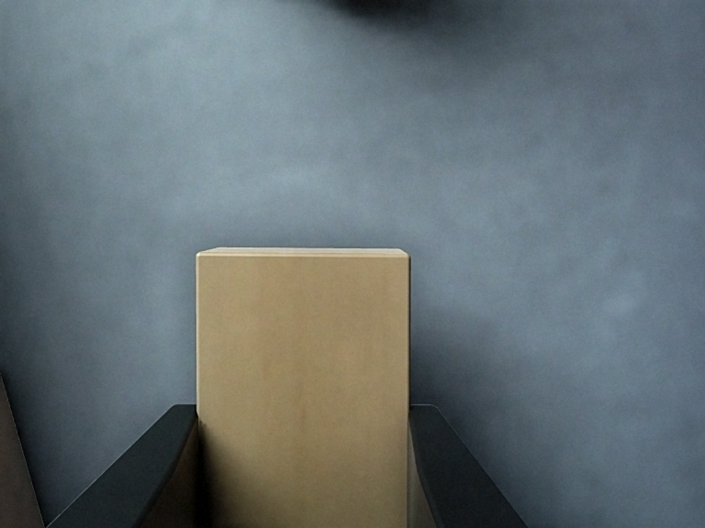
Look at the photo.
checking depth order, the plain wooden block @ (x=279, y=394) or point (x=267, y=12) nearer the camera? The plain wooden block @ (x=279, y=394).
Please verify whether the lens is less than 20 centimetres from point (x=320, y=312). Yes.
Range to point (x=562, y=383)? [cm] Roughly 11.7 centimetres.
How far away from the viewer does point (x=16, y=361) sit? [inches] Roughly 4.6 inches.
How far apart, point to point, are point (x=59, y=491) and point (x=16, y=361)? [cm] Roughly 2.5 centimetres.
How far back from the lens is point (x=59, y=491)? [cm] Roughly 11.8 centimetres.
